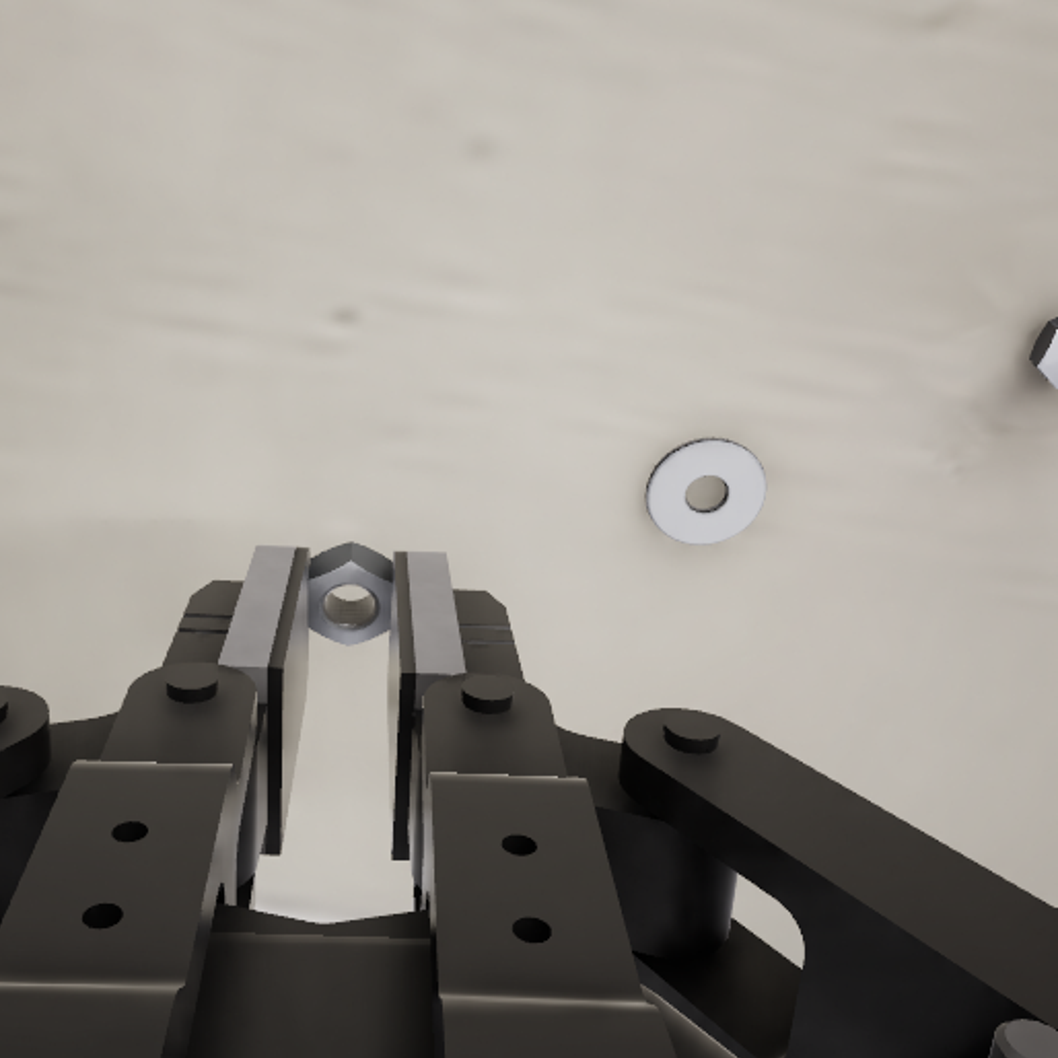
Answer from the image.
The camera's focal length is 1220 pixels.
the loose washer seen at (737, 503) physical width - 2.0 centimetres
